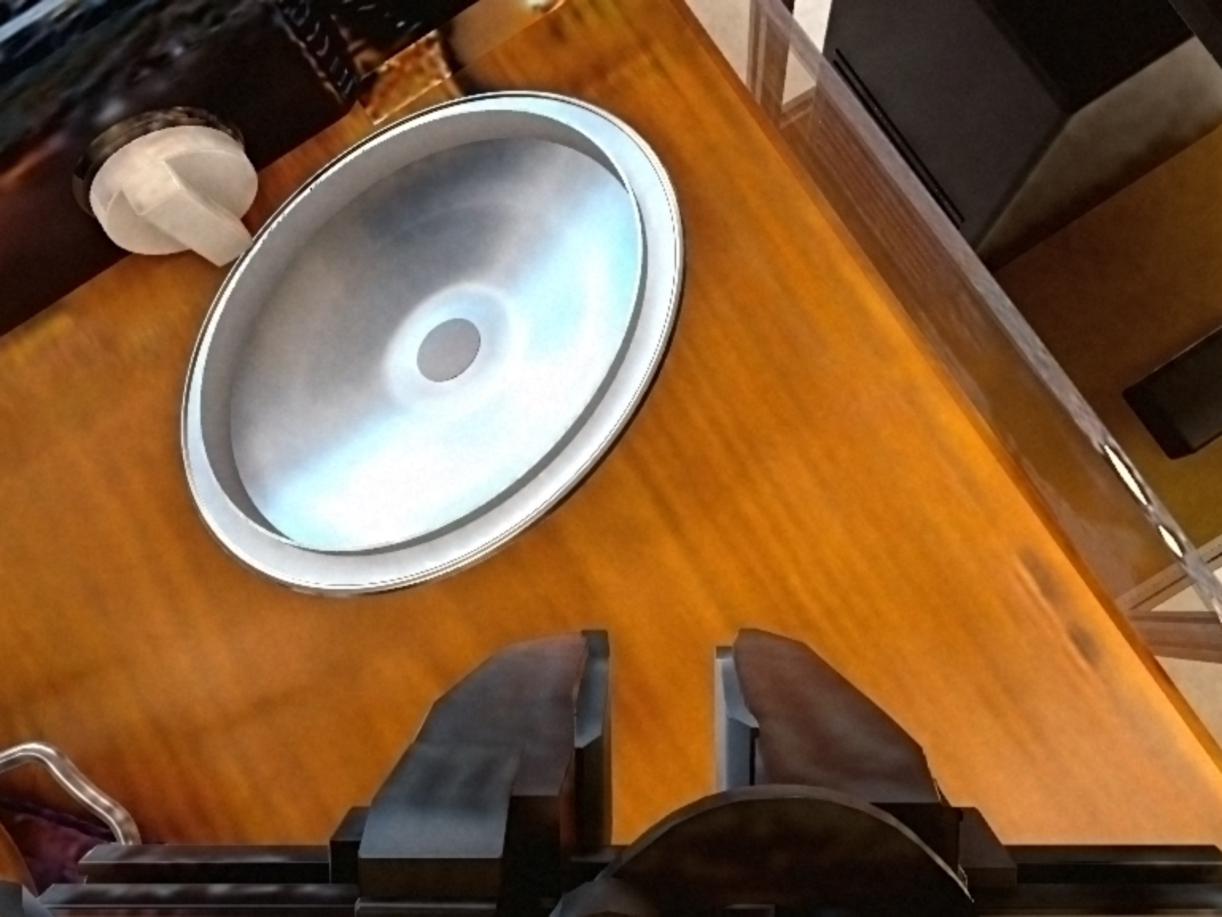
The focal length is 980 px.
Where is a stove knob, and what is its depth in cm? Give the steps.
Location: (169, 171)
Endpoints: (94, 178), (252, 202)
Size in pixels = sqrt((252 - 94)^2 + (202 - 178)^2) = 160 px
Actual size: about 2.8 cm
Depth = focal length * actual size / size in pixels = 980 * 2.8 / 160 = 17.1 cm
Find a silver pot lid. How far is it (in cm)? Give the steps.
Location: (487, 382)
Endpoints: (226, 551), (641, 136)
Size in pixels = sqrt((641 - 226)^2 + (551 - 136)^2) = 587 px
Actual size: about 9.7 cm
Depth = focal length * actual size / size in pixels = 980 * 9.7 / 587 = 16.2 cm
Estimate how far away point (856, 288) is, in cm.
18.5
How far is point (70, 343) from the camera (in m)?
0.194
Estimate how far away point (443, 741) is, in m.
0.087
